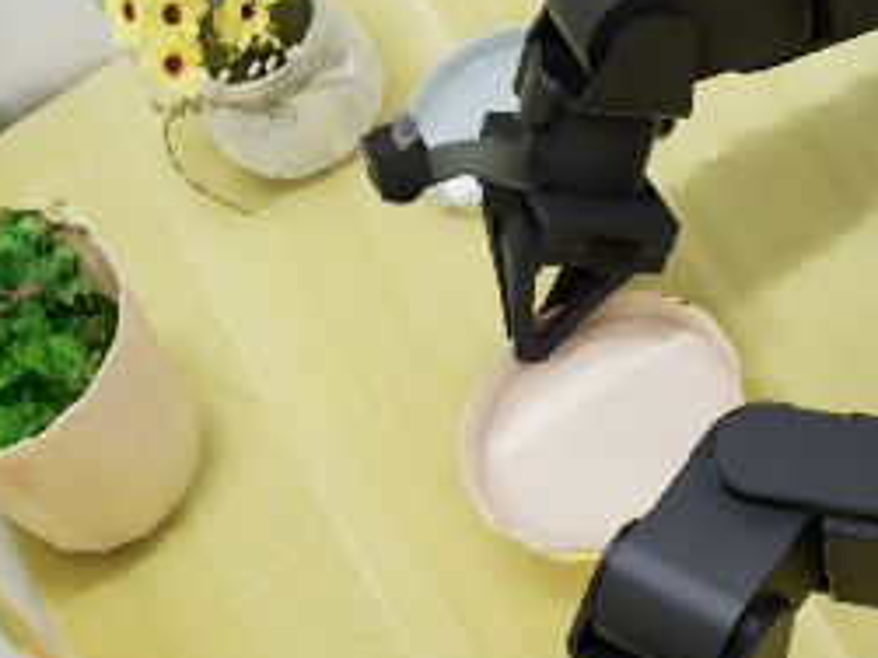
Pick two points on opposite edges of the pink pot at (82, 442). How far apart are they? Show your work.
True size ≈ 16.8 cm
Edge pixels: (68, 203), (68, 548)
Apparent size = 548 - 203 = 345 px
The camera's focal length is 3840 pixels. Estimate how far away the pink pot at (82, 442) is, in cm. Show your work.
Depth = focal length * true size / apparent size = 3840 * 16.8 / 345 = 187.0 cm
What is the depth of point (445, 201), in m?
1.908
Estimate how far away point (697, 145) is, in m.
1.899
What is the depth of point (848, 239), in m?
1.840
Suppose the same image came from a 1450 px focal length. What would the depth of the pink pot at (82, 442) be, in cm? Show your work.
Depth = focal length * true size / apparent size = 1450 * 16.8 / 345 = 70.6 cm
